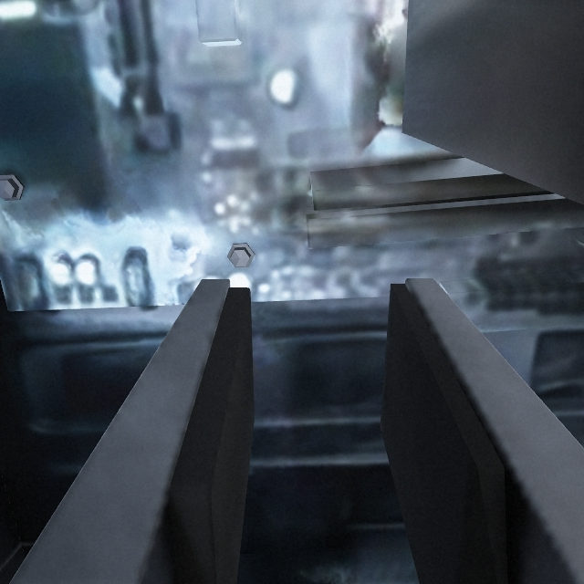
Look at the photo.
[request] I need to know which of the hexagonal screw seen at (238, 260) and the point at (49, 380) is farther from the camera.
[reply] The point at (49, 380).
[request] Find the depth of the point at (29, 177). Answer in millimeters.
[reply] 140 millimeters.
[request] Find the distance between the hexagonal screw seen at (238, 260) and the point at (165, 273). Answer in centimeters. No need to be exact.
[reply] 2 centimeters.
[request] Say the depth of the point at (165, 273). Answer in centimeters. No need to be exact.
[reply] 15 centimeters.
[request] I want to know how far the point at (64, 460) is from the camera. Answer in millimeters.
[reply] 182 millimeters.
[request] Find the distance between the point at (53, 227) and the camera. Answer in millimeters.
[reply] 145 millimeters.
